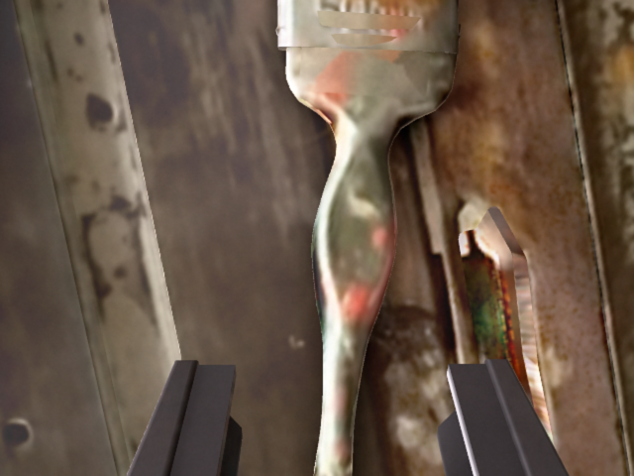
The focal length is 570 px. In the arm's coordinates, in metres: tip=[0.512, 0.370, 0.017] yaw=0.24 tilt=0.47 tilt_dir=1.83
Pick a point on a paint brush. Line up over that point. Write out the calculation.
Paint brush: pixel (381, 77)
Where the gripper would land: (335, 339)
Offset right in the image ≈ 0.013 m
Offset up in the image ≈ 0.076 m
Image right, in the arm's axes = (cos(yaw), sin(yaw)) = (cos(0.24), sin(0.24)) = (0.971, 0.238)
Image up, in the arm's axes = (-sin(yaw), cos(yaw)) = (-0.238, 0.971)
Move = offset right × image right + offset up × image up = 0.013 × (0.971, 0.238) + 0.076 × (-0.238, 0.971) = (-0.005, 0.077) m
New position = tip + move = (0.512, 0.370) + (-0.005, 0.077) = (0.507, 0.447) m
Distance to move = √((-0.005)² + 0.077²) = 0.077 m
Already lined up (within 0.02 m)? 0.077 ≥ 0.02, so no
